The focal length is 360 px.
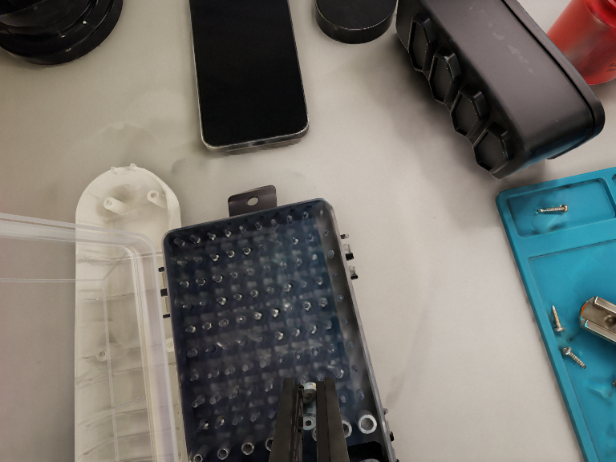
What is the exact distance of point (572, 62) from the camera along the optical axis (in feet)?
0.721

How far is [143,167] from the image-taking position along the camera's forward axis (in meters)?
0.239

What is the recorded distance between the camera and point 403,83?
24.2 centimetres

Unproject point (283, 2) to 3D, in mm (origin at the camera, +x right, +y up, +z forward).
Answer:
(-17, 161, 251)

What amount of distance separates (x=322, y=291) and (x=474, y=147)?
5.15 inches

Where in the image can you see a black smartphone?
[230,95]

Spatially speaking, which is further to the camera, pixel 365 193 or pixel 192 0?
pixel 192 0

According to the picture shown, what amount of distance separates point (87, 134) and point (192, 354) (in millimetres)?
178

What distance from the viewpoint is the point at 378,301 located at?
0.695 feet

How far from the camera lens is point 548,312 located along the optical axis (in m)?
0.202

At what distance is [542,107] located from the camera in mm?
174

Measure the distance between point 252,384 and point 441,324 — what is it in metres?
0.113

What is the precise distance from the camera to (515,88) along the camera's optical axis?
178 mm

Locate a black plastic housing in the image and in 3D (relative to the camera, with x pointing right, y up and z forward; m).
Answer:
(461, 50), at (0.081, 0.095, 0.187)

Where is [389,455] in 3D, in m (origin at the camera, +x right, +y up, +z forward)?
(0.035, -0.095, 0.151)

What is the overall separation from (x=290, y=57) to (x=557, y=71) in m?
0.154

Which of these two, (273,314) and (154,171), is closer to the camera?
(273,314)

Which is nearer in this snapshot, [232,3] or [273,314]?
[273,314]

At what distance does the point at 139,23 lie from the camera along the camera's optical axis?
10.40 inches
